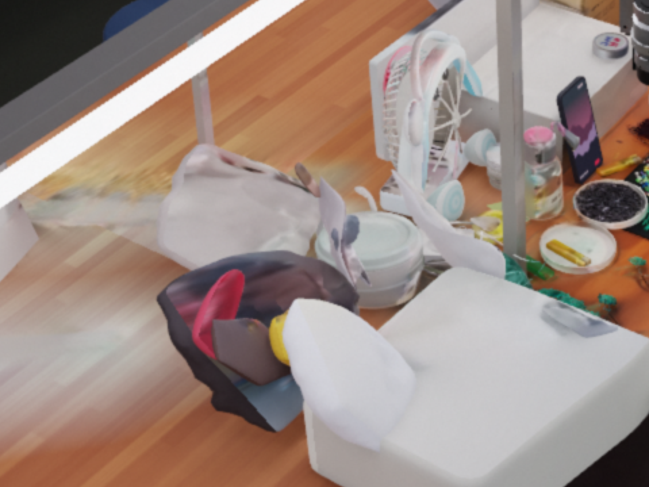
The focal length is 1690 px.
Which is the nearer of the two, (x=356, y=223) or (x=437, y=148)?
(x=356, y=223)

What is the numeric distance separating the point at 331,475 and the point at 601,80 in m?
0.889

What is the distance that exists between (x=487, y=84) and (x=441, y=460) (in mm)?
874

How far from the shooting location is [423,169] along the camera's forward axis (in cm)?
255.9

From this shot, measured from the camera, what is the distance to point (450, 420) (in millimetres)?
2140

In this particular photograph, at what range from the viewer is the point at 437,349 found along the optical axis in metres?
2.247

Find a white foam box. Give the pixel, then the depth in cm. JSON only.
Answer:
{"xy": [483, 421], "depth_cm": 213.3}

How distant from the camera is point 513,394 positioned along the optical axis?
2169mm

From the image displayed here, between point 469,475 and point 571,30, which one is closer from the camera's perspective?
point 469,475

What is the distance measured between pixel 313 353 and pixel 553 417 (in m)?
0.317

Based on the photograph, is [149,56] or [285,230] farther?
[285,230]

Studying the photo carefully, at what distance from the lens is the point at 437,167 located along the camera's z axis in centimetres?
271.7

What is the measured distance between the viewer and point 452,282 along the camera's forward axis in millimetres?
2358

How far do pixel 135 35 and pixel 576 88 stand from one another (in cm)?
115.5

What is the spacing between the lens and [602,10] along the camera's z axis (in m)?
2.964

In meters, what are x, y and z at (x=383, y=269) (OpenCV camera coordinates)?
(0.086, 0.039, 2.464)

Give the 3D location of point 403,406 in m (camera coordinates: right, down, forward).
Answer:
(0.101, 0.209, 2.160)

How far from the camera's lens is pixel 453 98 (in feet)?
9.010
